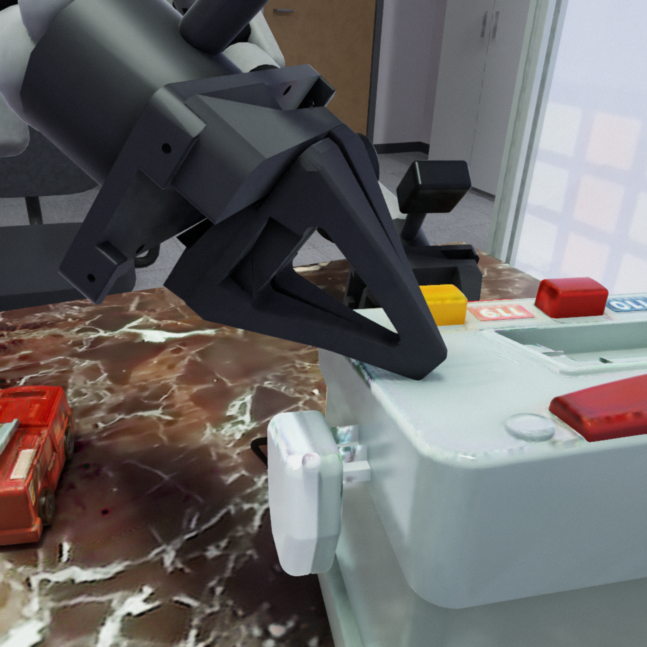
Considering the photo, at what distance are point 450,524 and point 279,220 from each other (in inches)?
3.74

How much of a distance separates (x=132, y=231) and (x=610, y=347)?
211 millimetres

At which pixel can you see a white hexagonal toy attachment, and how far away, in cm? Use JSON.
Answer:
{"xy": [306, 454], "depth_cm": 17.9}

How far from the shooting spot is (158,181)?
0.458 feet

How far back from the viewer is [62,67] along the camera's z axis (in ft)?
0.530

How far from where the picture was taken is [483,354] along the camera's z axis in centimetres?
22.0

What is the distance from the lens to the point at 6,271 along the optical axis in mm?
1314

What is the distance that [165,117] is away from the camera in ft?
0.434

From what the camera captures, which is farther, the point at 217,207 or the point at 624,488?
the point at 624,488

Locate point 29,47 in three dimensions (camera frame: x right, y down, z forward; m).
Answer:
(-0.086, -0.081, 0.174)

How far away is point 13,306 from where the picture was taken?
1.224 m

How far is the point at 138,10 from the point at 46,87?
34 millimetres

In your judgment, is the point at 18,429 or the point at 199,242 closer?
the point at 199,242

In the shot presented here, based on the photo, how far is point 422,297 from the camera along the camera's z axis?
18.9 centimetres

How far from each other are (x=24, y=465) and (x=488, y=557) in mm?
257

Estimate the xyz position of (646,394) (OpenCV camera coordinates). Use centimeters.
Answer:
(9.0, 2.0, 16.6)

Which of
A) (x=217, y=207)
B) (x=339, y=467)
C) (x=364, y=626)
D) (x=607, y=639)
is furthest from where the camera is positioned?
(x=364, y=626)

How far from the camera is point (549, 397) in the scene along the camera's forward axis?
0.588 feet
